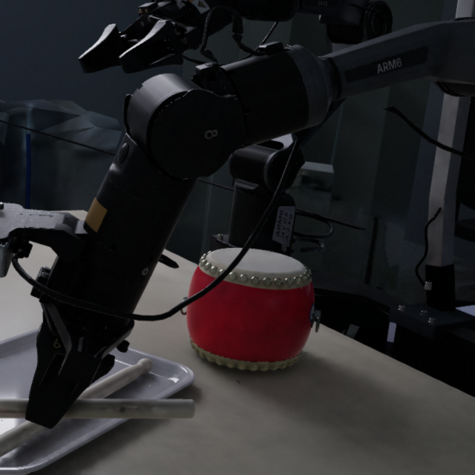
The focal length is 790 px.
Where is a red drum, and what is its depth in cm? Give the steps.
Position in the image: (270, 292)
Opposite edges: (209, 361), (310, 271)
Apparent size = sqrt((310 - 209)^2 + (361 - 271)^2) = 135 px
Physical size: about 14.3 cm
Depth = focal length * physical size / apparent size = 790 * 14.3 / 135 = 83.7 cm
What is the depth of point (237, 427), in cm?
69.6
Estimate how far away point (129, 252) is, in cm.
52.1
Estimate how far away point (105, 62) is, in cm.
99.9
